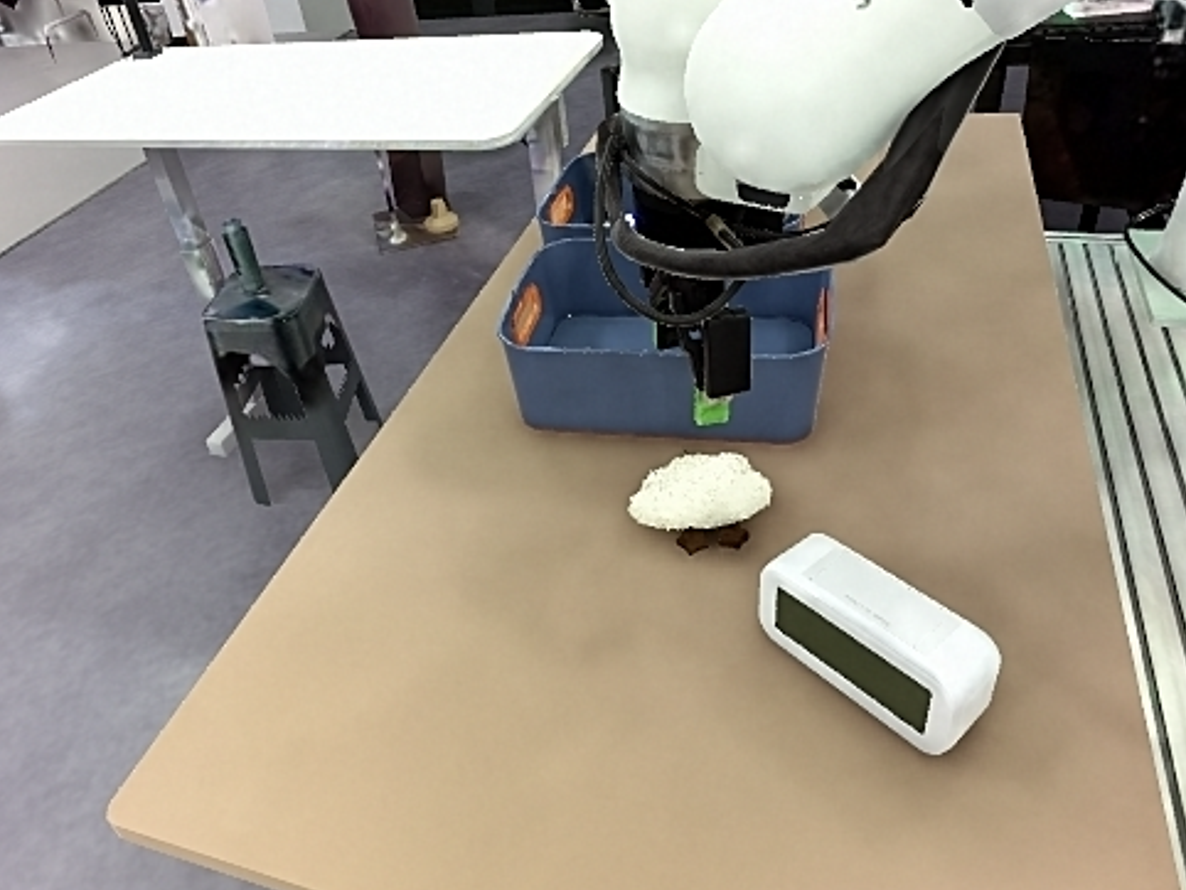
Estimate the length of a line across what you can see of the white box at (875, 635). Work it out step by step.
Actual size ~ 8.1 cm
Edge pixels: (837, 688), (912, 587)
Size in the image = sqrt((912 - 837)**2 + (688 - 587)**2) = 126 px
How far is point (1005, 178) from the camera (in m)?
1.100
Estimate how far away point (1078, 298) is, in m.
1.131
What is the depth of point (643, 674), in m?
0.594
